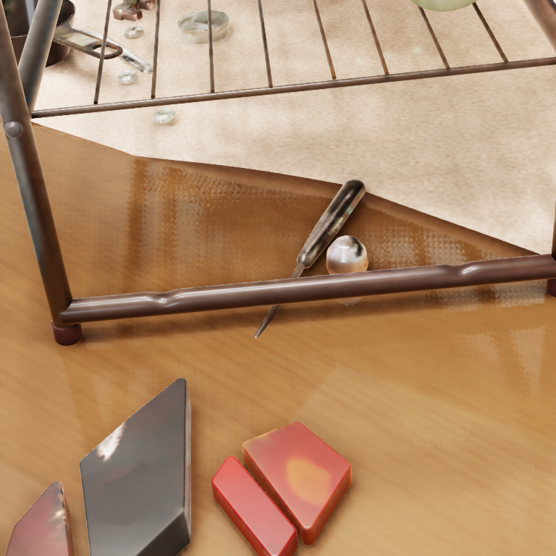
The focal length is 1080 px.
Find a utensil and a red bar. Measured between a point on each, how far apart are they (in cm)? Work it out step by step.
Utensil: pixel (310, 247), depth ≈ 66.3 cm
Red bar: pixel (255, 508), depth ≈ 49.6 cm
Difference across the image ≈ 12.8 cm
Depth difference = 66.3 - 49.6 = 16.7 cm
Total distance = sqrt(difference across the image^2 + depth difference^2) = sqrt(12.8^2 + 16.7^2) = 21.0 cm
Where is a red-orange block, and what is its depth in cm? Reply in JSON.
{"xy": [308, 496], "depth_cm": 50.0}
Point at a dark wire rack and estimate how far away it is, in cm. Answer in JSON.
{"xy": [100, 308], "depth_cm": 60.8}
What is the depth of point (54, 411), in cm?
57.8
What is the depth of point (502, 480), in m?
0.515
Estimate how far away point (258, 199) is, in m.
0.732
